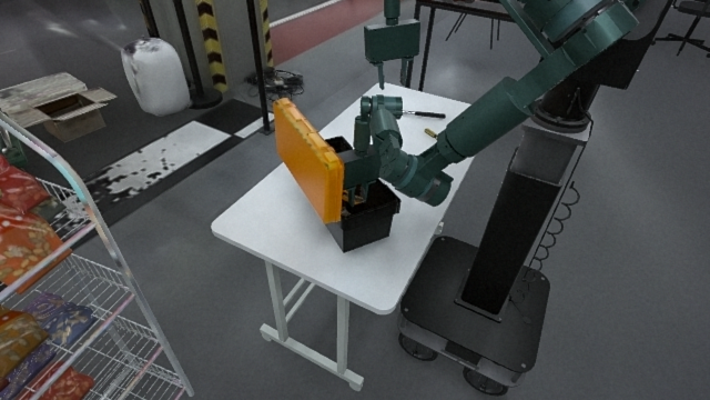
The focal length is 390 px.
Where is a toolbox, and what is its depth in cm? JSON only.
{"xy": [304, 146], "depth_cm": 92.8}
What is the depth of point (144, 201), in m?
2.308
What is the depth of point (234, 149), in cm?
275.7
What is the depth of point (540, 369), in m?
1.618
